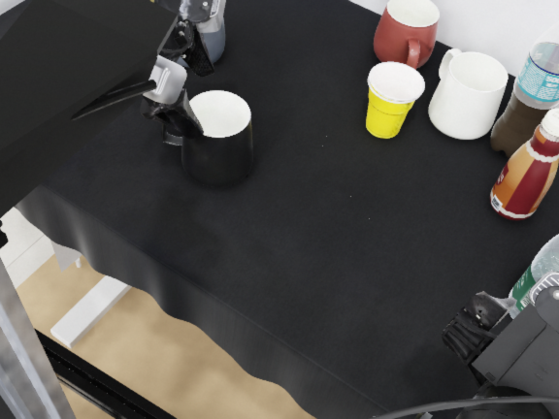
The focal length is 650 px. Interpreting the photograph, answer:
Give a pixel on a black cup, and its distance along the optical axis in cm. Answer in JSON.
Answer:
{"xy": [217, 120], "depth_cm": 87.2}

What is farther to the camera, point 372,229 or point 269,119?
point 269,119

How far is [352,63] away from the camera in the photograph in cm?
102.2

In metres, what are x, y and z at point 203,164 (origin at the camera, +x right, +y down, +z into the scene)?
(-0.096, -0.057, 0.814)

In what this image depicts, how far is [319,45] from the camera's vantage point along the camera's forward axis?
1.043 metres

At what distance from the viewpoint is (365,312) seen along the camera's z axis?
0.753 metres

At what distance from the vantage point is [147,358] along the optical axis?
4.881ft

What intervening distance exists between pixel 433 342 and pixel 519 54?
51.4cm

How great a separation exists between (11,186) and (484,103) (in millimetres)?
710

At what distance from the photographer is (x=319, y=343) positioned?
2.375 feet

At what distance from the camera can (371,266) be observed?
2.600 ft

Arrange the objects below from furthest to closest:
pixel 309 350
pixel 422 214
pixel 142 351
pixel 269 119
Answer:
pixel 142 351 > pixel 269 119 > pixel 422 214 > pixel 309 350

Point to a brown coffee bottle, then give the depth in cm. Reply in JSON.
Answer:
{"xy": [511, 186], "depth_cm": 81.1}

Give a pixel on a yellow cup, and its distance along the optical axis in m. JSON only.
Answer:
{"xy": [380, 126], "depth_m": 0.907}

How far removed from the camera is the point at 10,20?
1019 mm

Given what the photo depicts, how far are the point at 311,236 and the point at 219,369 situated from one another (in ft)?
2.533

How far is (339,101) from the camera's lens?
0.966 metres

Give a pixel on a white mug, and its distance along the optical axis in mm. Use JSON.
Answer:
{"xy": [460, 111], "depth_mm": 898}

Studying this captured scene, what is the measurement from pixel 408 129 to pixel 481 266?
0.239 metres

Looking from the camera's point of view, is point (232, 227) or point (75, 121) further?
point (232, 227)

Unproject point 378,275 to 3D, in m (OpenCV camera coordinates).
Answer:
(0.119, 0.080, 0.785)
